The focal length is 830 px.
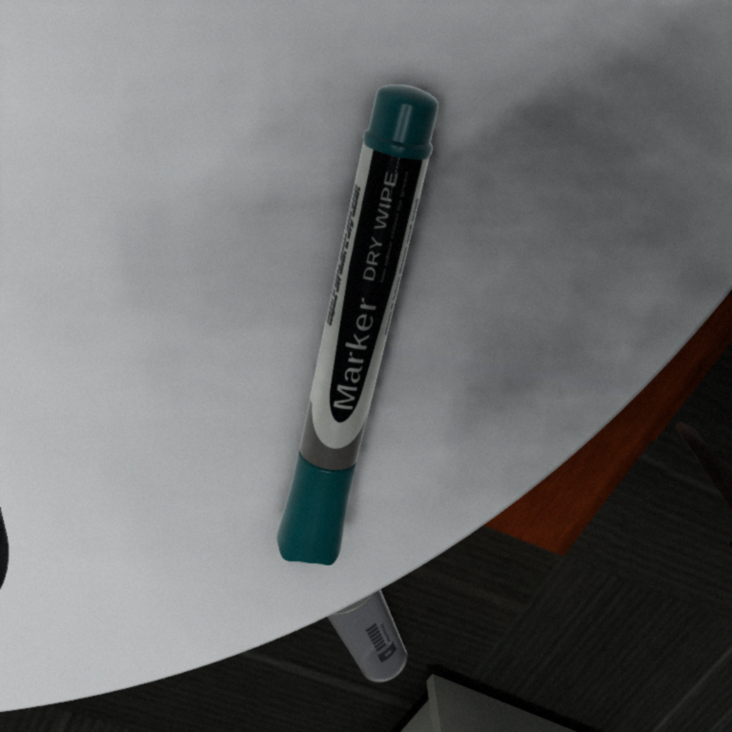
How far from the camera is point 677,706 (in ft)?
4.494

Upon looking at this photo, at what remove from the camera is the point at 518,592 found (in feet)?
4.068

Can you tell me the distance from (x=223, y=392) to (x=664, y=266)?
0.121 m

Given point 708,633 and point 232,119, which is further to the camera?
point 708,633

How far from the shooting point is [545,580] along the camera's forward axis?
123.1cm

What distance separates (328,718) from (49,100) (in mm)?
1322

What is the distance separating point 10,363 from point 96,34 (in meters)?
0.089

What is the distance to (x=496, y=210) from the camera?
8.14 inches

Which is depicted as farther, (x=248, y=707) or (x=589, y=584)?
(x=248, y=707)

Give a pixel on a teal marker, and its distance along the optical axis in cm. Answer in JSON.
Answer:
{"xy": [395, 192], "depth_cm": 18.7}

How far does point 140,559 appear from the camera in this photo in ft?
0.834

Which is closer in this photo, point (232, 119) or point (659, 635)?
point (232, 119)

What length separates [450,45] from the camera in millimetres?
188

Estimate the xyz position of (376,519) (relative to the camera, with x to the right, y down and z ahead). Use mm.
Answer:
(3, 46, 250)

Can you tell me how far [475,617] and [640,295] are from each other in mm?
1118

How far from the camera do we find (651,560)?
4.005 ft

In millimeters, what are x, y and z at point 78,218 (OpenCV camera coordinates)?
(-70, -36, 204)

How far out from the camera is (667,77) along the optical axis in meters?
0.193
